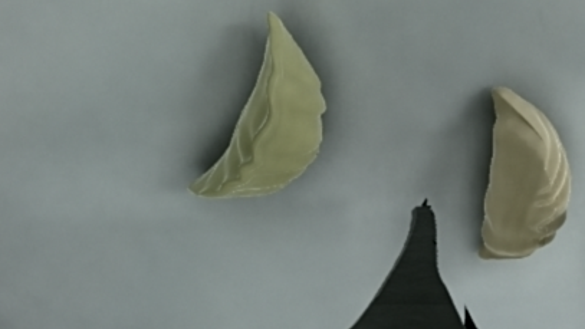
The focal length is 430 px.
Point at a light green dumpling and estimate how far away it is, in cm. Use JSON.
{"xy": [269, 128], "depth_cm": 10.2}
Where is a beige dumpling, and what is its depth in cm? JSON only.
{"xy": [544, 180], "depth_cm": 10.8}
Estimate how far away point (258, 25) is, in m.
0.12
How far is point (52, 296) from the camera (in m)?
0.16
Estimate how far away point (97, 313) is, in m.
0.16
